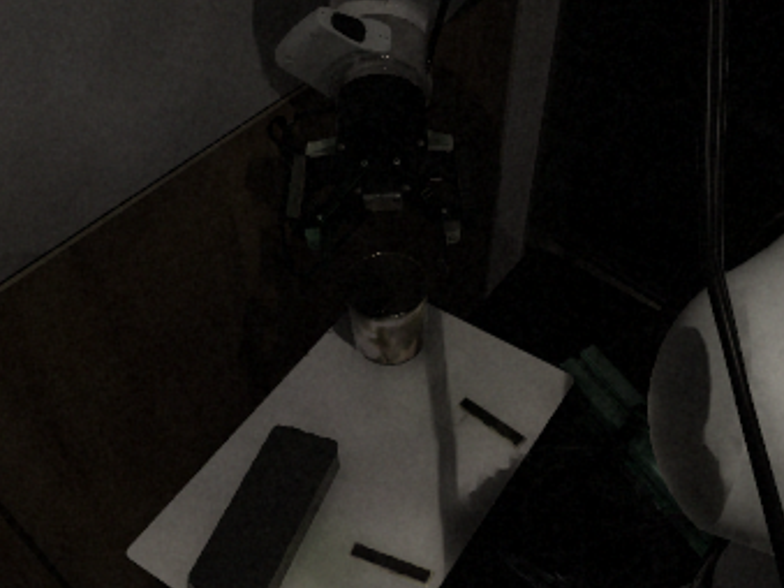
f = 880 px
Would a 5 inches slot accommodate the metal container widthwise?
Yes.
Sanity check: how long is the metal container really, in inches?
3.6
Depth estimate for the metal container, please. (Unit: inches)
28.4
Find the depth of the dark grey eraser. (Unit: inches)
23.4
